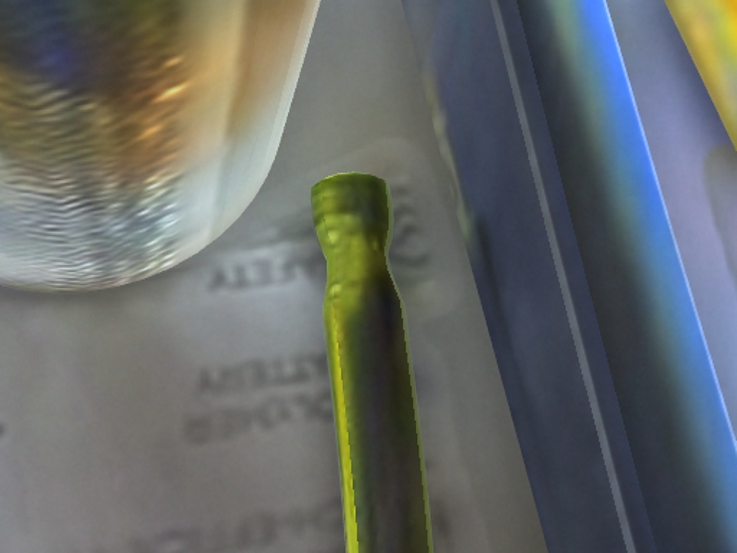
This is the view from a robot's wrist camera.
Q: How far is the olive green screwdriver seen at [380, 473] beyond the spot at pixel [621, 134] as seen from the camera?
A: The olive green screwdriver seen at [380, 473] is 3.9 cm farther back.
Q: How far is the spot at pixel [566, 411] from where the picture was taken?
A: Somewhere near 9.7 cm.
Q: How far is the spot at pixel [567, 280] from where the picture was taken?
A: It's 7.0 cm away.
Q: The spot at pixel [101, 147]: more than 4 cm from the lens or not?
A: Yes
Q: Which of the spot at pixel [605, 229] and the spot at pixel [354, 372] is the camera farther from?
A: The spot at pixel [354, 372] is deeper.
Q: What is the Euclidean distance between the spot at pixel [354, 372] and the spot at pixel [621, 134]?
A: Around 5.7 cm, point to point.
